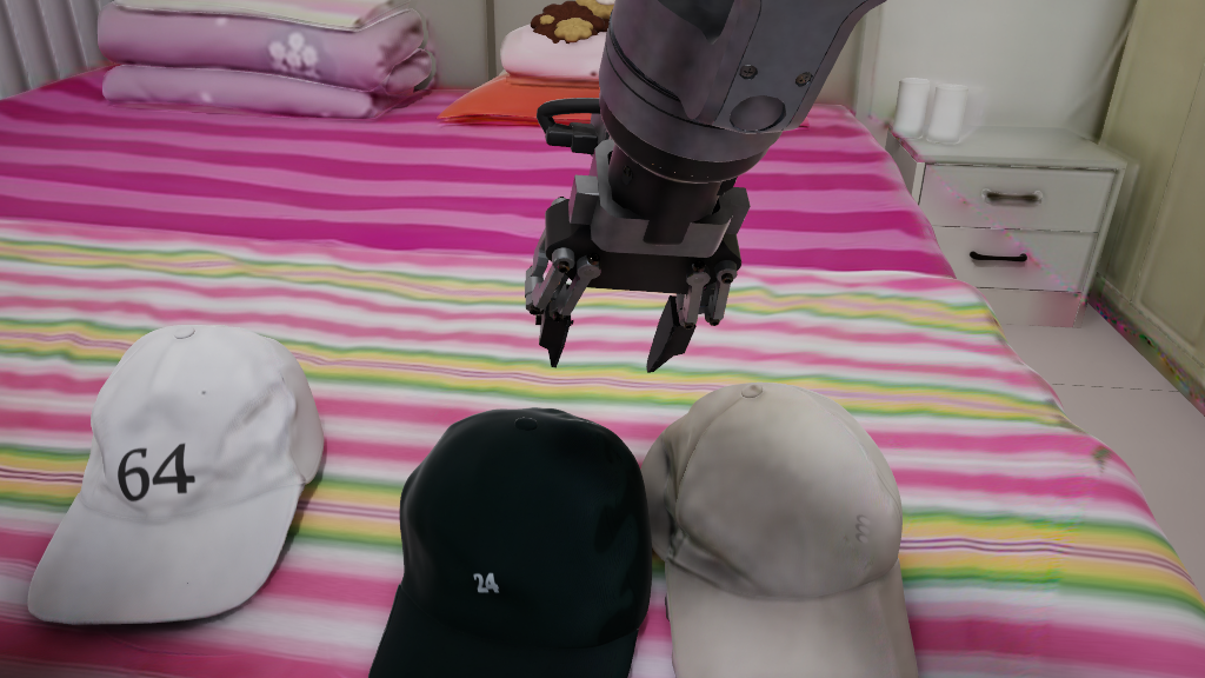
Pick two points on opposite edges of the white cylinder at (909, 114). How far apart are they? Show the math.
Real size ≈ 15.3 cm
Edge pixels: (906, 138), (915, 77)
Size in pixels = sqrt((915 - 906)^2 + (138 - 77)^2) = 62 px
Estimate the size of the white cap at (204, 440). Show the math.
Real size ≈ 22.4 cm
Edge pixels: (139, 623), (244, 329)
Size in pixels = sqrt((244 - 139)^2 + (623 - 329)^2) = 312 px
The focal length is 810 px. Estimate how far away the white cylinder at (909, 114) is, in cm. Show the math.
Distance = focal length * real size / size in pixels = 810 * 15.3 / 62 = 199.9 cm
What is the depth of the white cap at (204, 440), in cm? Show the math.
Distance = focal length * real size / size in pixels = 810 * 22.4 / 312 = 58.2 cm
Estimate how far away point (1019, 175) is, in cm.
197.3
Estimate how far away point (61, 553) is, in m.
0.561
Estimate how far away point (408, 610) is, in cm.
51.4
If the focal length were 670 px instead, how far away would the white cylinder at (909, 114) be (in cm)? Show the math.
Distance = focal length * real size / size in pixels = 670 * 15.3 / 62 = 165.3 cm
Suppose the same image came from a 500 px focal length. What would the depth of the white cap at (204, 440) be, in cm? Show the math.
Distance = focal length * real size / size in pixels = 500 * 22.4 / 312 = 35.9 cm
